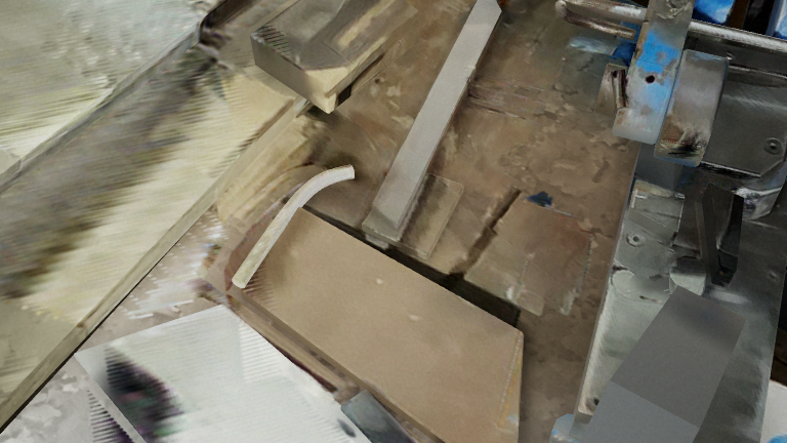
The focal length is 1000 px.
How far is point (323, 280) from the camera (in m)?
0.57
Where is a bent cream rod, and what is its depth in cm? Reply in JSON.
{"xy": [265, 245], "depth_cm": 58.3}
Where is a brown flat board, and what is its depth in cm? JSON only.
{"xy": [340, 279], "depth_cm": 57.5}
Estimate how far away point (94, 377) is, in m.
0.55
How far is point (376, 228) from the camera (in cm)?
60.1
